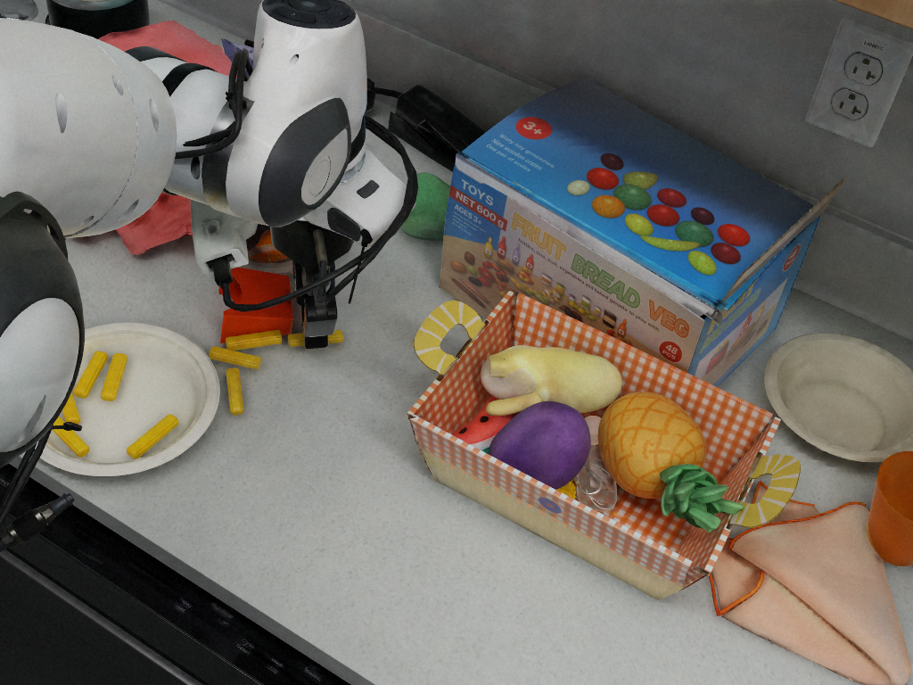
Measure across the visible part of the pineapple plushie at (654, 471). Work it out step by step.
True span ≈ 7.9 cm
Edges: (625, 491), (704, 439)
Apparent span = √((704 - 625)² + (491 - 439)²) = 95 px
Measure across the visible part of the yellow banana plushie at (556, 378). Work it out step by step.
True span ≈ 12.2 cm
Edges: (481, 381), (621, 376)
Apparent span = √((621 - 481)² + (381 - 376)²) = 140 px
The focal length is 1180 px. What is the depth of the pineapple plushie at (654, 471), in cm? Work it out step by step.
Distance = focal length × true span / apparent span = 1180 × 7.9 / 95 = 98.1 cm
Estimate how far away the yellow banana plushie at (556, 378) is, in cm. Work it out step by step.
Distance = focal length × true span / apparent span = 1180 × 12.2 / 140 = 102.8 cm
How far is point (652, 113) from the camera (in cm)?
124.1
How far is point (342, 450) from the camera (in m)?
1.060
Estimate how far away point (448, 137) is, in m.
1.309
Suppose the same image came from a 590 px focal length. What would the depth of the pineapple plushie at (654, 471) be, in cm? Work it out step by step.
Distance = focal length × true span / apparent span = 590 × 7.9 / 95 = 49.1 cm
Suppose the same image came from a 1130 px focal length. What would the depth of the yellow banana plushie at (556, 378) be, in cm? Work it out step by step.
Distance = focal length × true span / apparent span = 1130 × 12.2 / 140 = 98.5 cm
